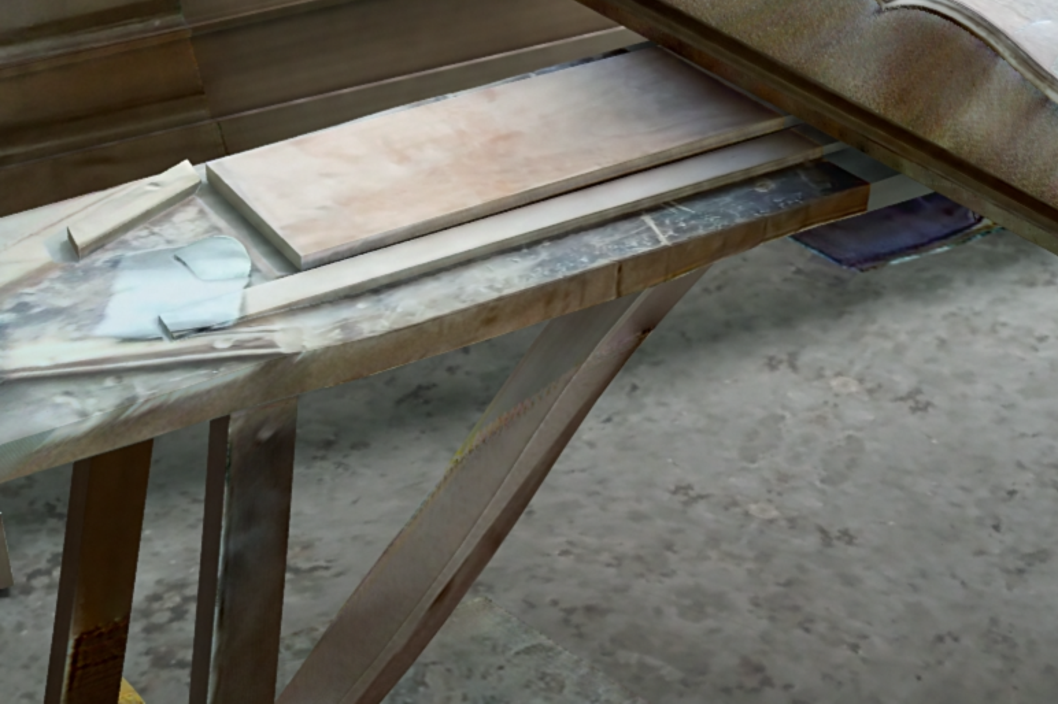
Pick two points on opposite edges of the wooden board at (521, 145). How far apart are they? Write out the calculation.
Real span ≈ 46.8 cm
Endpoints: (246, 218), (741, 88)
Span in the image = √((741 − 246)² + (218 − 88)²) = 512 px
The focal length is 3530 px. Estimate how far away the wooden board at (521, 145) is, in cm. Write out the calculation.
Depth = focal length × real span ÷ span in the image = 3530 × 46.8 ÷ 512 = 322.7 cm
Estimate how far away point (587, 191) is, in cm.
305.0
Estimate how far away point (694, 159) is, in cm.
309.3
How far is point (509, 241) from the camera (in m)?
2.99
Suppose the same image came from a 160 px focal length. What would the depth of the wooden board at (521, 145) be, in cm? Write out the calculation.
Depth = focal length × real span ÷ span in the image = 160 × 46.8 ÷ 512 = 14.6 cm
